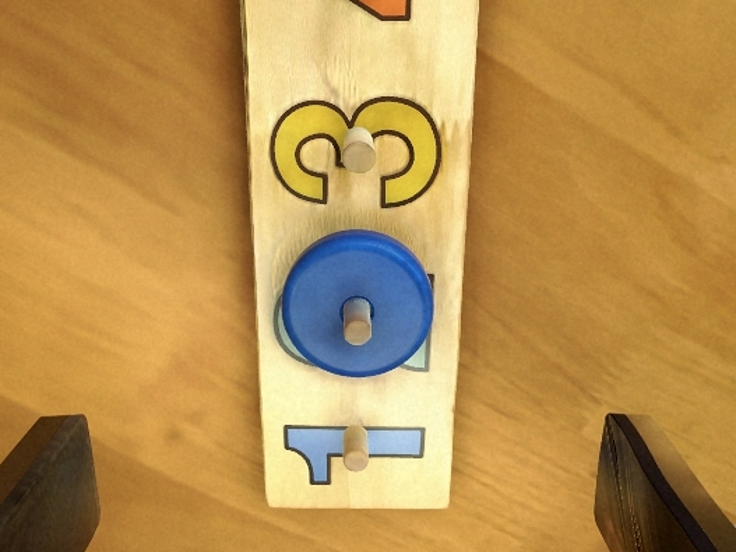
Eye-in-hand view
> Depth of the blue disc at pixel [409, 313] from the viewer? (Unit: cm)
17.4 cm
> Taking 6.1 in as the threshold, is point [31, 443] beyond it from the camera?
nope
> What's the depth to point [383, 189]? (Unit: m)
0.173 m
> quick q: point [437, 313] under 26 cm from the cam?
yep
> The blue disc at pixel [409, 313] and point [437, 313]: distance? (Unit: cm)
1.4 cm
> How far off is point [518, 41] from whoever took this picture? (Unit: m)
0.173 m
